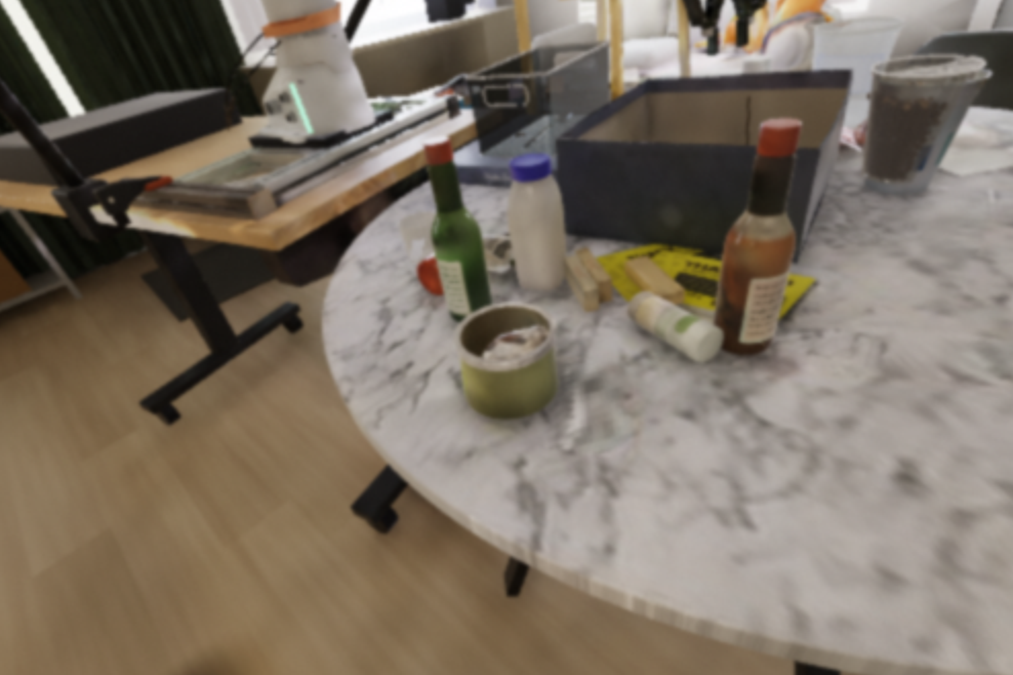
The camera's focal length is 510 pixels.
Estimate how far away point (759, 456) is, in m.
0.342
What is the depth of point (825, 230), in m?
0.566
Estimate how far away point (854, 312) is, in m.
0.447
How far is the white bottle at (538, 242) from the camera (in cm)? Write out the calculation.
Physical size ≈ 11.5 cm
Edge pixels: (531, 180), (544, 290)
Apparent size = √((544 − 531)² + (290 − 180)²) = 111 px
Depth = focal length × physical size ÷ apparent size = 510 × 11.5 ÷ 111 = 52.8 cm
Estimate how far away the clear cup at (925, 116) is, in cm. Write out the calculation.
Physical size ≈ 15.0 cm
Edge pixels: (919, 192), (931, 55)
Apparent size = √((931 − 919)² + (192 − 55)²) = 138 px
Depth = focal length × physical size ÷ apparent size = 510 × 15.0 ÷ 138 = 55.4 cm
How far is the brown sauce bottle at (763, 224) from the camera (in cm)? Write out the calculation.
Physical size ≈ 17.8 cm
Edge pixels: (734, 354), (788, 119)
Apparent size = √((788 − 734)² + (354 − 119)²) = 241 px
Depth = focal length × physical size ÷ apparent size = 510 × 17.8 ÷ 241 = 37.7 cm
